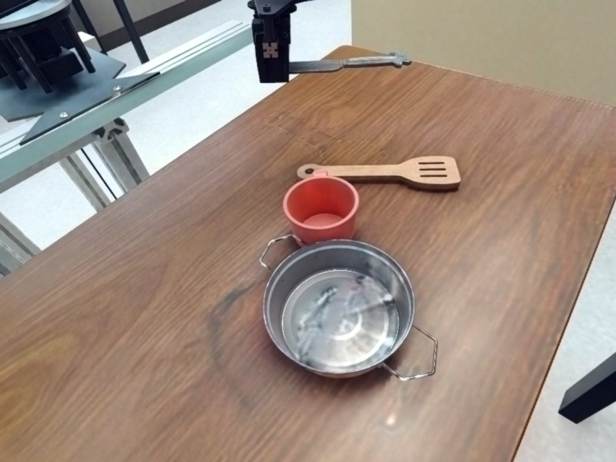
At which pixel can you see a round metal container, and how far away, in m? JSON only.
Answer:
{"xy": [350, 306], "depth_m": 0.271}

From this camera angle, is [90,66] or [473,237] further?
[90,66]

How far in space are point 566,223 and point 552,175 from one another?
5.9 centimetres

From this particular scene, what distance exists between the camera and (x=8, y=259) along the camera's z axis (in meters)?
0.44

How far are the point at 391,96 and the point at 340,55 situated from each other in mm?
139

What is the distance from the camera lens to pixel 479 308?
261mm

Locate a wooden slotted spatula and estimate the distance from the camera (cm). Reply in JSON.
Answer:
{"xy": [430, 167], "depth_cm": 35.1}

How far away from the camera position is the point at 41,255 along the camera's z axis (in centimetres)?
34.1

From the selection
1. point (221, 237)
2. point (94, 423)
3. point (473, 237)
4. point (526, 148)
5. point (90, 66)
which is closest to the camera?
point (94, 423)

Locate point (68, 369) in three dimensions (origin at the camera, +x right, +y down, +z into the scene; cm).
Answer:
(-17.1, 9.9, 26.5)

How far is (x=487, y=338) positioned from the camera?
247 mm

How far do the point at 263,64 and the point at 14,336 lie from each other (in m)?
0.29

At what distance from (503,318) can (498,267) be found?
4.4 cm

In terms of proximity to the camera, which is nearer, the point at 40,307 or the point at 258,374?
the point at 258,374

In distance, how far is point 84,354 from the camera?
0.27m

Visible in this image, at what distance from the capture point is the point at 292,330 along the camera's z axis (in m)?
0.26

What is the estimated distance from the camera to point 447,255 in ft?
0.96

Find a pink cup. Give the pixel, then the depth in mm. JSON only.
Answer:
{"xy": [323, 194], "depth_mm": 318}

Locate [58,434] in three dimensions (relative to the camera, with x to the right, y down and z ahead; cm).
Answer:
(-15.9, 13.0, 23.6)

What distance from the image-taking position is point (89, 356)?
27.0cm

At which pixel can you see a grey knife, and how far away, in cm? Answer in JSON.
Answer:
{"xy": [310, 64], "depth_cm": 30.9}
